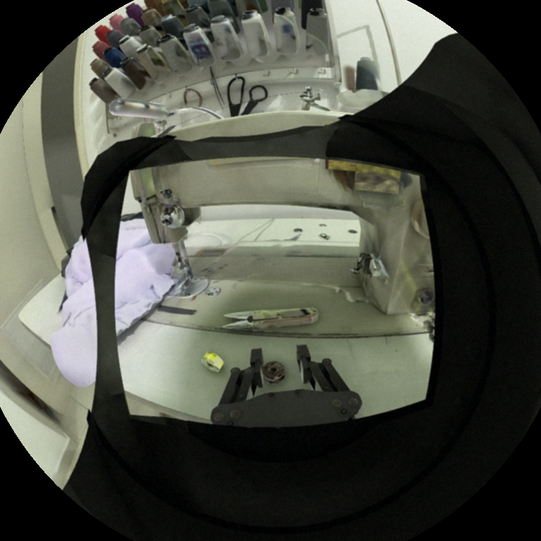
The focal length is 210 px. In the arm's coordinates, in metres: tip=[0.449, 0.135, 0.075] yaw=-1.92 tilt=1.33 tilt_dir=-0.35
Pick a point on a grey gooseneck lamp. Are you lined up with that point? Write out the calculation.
Grey gooseneck lamp: at (138, 111)
Spot straight below the gripper: (280, 364)
Error right in the image ~ -0.143 m
Error up in the image ~ 0.138 m
Image right, in the arm's axes = (cos(yaw), sin(yaw)) = (cos(-1.92), sin(-1.92)) = (-0.342, -0.940)
Image up, in the arm's axes = (-sin(yaw), cos(yaw)) = (0.940, -0.342)
Move = error right * image right + error up * image up = -0.143 * (-0.342, -0.940) + 0.138 * (0.940, -0.342) = (0.179, 0.087) m
Target = tip + move = (0.449, 0.135) + (0.179, 0.087) = (0.628, 0.222) m
Distance to move = sqrt(0.179**2 + 0.087**2) = 0.199 m
Lined up (within 0.02 m)? 0.199 >= 0.02, so no
